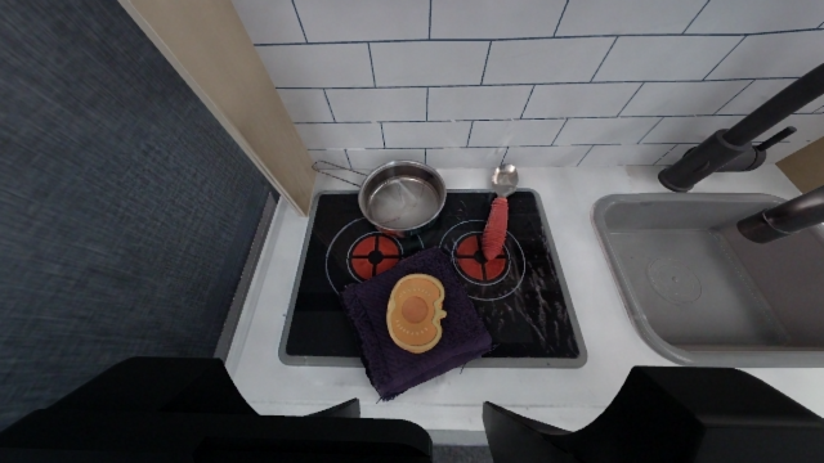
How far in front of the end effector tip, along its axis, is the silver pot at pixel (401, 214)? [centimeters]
17.7 centimeters
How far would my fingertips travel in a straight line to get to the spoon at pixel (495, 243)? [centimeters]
16.7 centimeters
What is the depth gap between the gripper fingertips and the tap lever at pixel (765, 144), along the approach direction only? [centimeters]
17.4 centimeters
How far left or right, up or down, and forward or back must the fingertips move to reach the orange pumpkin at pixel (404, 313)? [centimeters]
Left 1.3 centimeters, then up 1.3 centimeters, then forward 6.9 centimeters
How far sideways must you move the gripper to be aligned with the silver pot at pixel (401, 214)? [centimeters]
Left 2.4 centimeters
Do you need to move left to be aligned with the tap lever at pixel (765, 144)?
Nope
